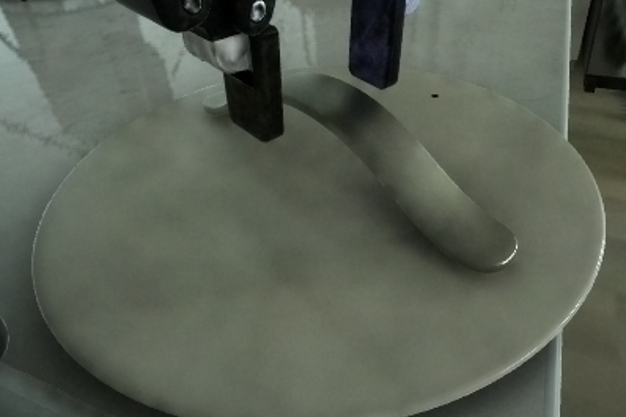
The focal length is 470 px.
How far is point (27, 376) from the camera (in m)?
0.12
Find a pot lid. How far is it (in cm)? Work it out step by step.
Pixel: (153, 268)
Edge pixels: (33, 247), (603, 247)
Apparent span = 603 - 33 = 570 px
Actual span ~ 17.8 cm
Depth = focal length * actual span / apparent span = 470 * 17.8 / 570 = 14.7 cm
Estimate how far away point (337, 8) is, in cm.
41.0
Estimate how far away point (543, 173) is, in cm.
17.3
